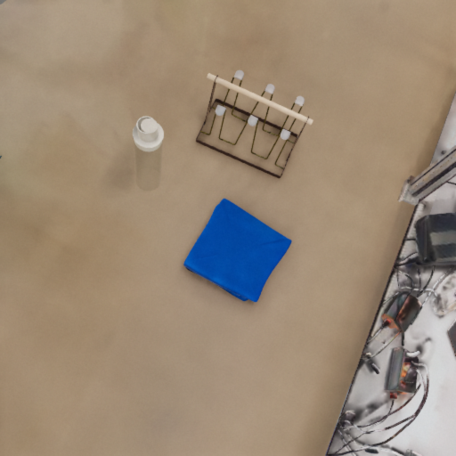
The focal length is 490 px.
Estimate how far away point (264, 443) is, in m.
1.026
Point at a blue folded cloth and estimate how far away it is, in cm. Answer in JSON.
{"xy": [244, 264], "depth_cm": 111.0}
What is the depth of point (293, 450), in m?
1.031
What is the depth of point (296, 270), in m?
1.151
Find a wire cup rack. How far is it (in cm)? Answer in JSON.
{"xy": [239, 76], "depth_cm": 109.9}
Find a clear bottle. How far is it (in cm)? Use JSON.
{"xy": [150, 169], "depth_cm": 104.2}
